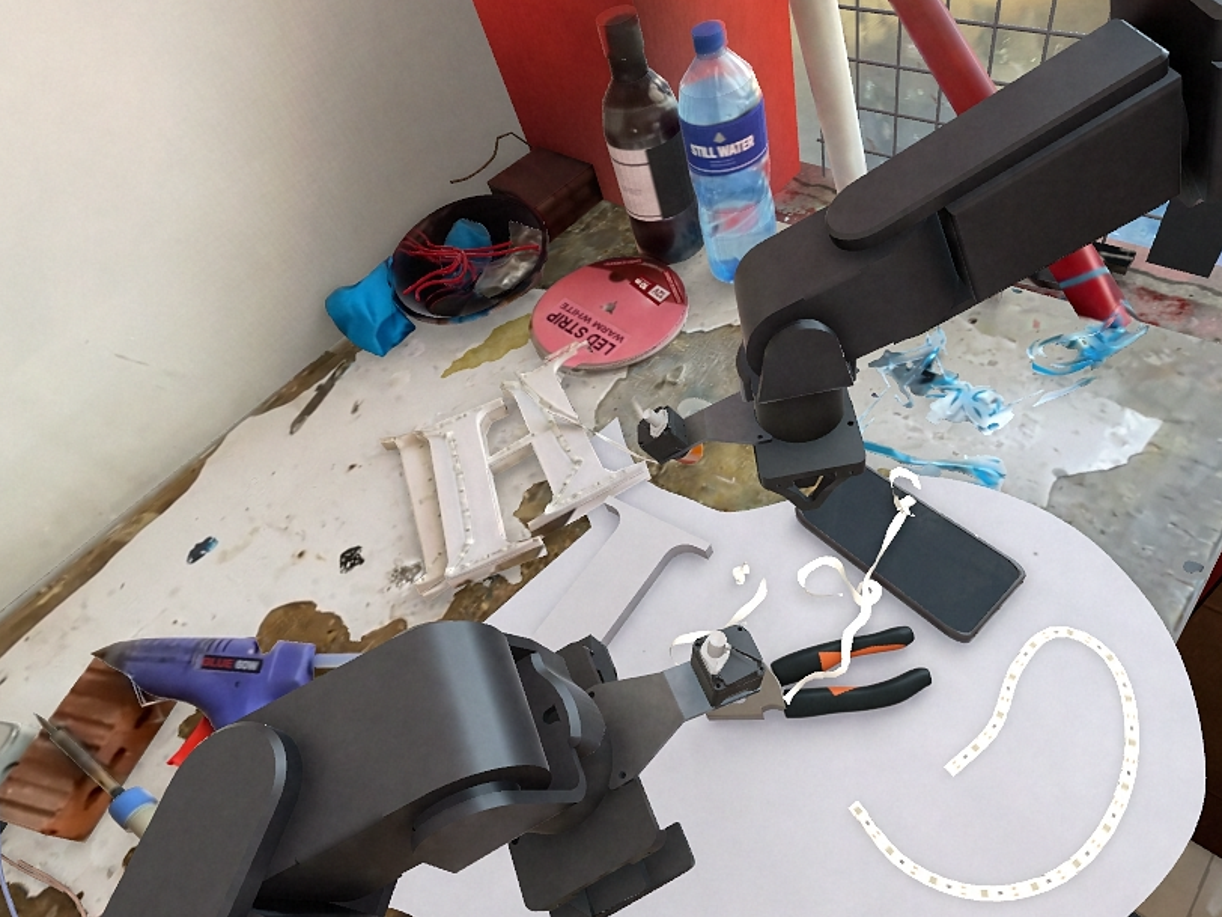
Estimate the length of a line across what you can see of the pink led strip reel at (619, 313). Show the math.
Actual size ≈ 17.9 cm
Endpoints: (531, 343), (685, 291)
Apparent size = √((685 - 531)² + (343 - 291)²) = 163 px
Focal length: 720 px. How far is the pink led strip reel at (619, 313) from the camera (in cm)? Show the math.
Depth = focal length × actual size / apparent size = 720 × 17.9 / 163 = 79.1 cm
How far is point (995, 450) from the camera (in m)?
0.613
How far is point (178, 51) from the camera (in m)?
0.646
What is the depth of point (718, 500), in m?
0.639
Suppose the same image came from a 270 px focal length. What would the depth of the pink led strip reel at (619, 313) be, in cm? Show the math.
Depth = focal length × actual size / apparent size = 270 × 17.9 / 163 = 29.7 cm
